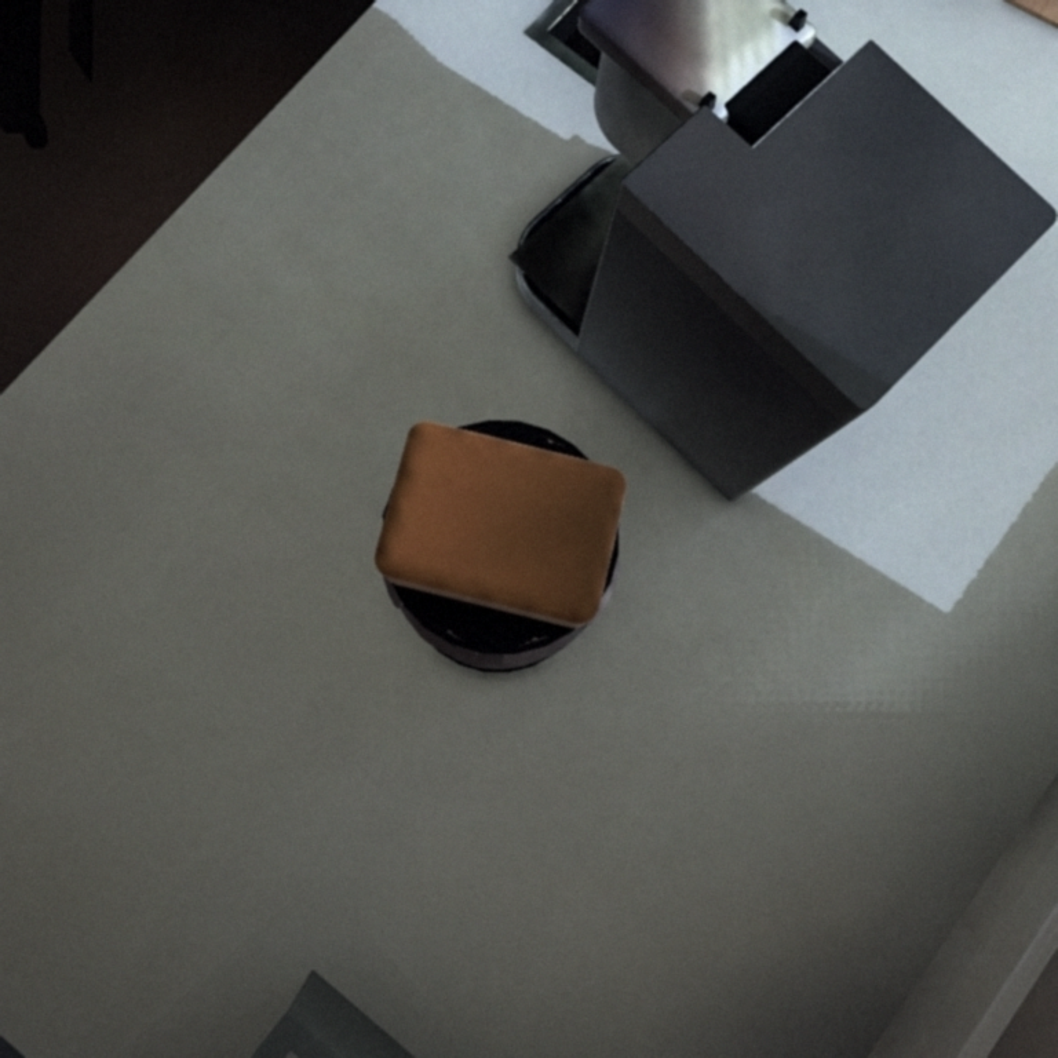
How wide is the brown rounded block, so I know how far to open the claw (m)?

about 0.136 m

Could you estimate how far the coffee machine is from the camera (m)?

about 0.608 m

